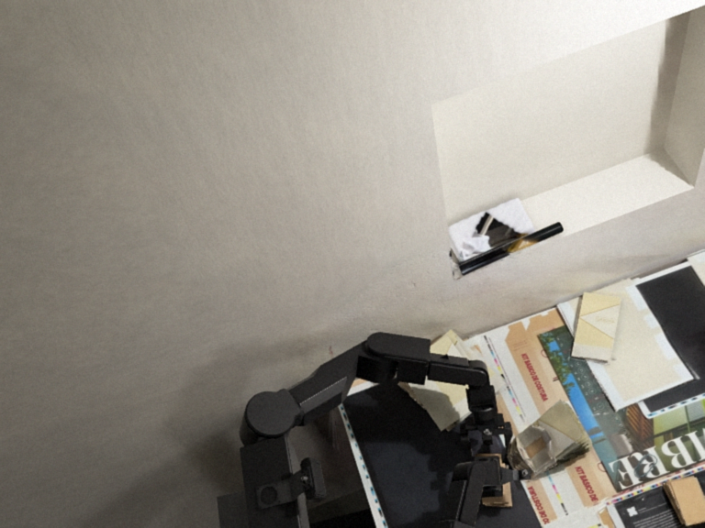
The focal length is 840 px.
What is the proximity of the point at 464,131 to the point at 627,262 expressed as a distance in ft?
2.507

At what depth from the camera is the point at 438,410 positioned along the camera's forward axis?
2.344m

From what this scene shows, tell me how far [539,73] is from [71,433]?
152.9 cm

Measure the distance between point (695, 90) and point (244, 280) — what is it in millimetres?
1206

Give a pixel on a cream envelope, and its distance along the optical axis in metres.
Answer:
(587,338), 2.442 metres

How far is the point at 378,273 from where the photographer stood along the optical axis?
213.6 cm

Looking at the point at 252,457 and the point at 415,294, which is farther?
the point at 415,294

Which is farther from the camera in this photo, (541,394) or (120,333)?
(541,394)

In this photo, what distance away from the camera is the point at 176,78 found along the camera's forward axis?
147.4 centimetres

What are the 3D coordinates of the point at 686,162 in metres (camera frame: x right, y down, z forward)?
(0.903, -0.274, 2.280)

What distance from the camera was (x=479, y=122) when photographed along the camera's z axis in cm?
205.4

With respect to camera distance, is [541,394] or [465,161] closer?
[465,161]

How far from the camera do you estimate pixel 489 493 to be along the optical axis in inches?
84.26

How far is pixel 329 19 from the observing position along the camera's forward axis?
58.17 inches

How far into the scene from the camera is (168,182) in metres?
1.663

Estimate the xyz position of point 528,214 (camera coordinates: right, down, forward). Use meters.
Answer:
(0.487, -0.136, 2.333)

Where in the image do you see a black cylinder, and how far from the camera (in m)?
[536,239], 2.253 m

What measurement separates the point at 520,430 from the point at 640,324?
482 mm

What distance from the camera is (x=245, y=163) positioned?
1688 millimetres
